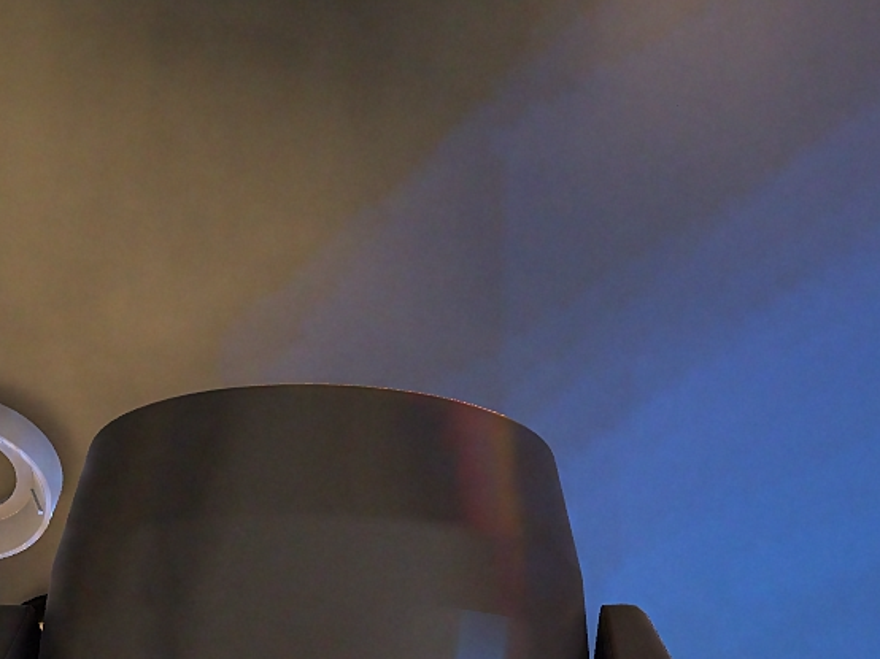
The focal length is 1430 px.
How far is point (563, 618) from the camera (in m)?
0.10
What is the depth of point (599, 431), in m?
0.29
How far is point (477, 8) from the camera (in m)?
0.24
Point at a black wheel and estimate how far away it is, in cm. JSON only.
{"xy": [258, 623], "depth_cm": 9.3}
